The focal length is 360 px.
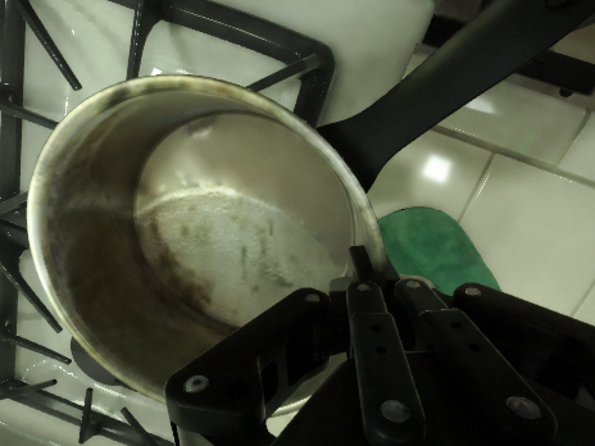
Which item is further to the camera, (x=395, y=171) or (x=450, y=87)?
(x=395, y=171)

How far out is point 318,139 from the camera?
0.424ft

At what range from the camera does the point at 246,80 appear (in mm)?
293

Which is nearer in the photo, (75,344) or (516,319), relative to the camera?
(516,319)

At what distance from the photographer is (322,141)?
129 millimetres

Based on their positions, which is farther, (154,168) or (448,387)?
(154,168)

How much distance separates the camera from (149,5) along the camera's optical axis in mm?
246

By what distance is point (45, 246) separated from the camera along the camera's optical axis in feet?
0.568

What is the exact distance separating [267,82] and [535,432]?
0.753 ft

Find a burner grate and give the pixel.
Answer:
(298, 59)

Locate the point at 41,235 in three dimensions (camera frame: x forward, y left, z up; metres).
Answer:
(0.170, 0.119, -0.006)

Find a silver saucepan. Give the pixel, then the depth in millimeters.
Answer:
[123, 185], 206 millimeters

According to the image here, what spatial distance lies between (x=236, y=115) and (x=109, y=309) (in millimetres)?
126

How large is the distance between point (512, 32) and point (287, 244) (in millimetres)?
138

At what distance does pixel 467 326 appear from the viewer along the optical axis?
0.313ft

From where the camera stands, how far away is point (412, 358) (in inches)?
3.72

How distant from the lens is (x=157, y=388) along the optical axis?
191 mm

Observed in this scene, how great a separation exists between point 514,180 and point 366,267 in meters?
0.177

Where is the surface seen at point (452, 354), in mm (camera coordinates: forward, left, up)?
(87, -37, -32)
